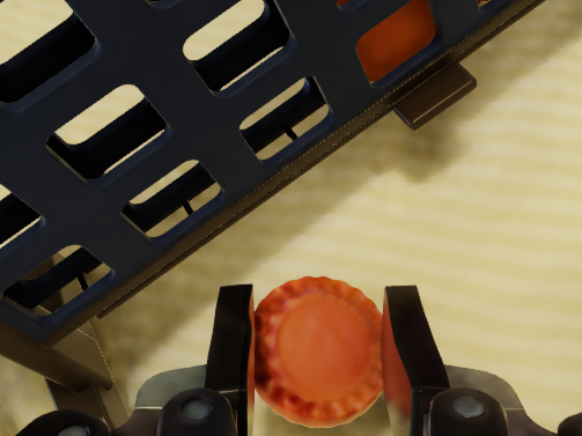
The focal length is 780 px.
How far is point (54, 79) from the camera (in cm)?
15.5
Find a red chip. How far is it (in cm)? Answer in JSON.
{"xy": [341, 362], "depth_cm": 16.8}
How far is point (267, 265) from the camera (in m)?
0.238
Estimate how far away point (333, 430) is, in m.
0.204
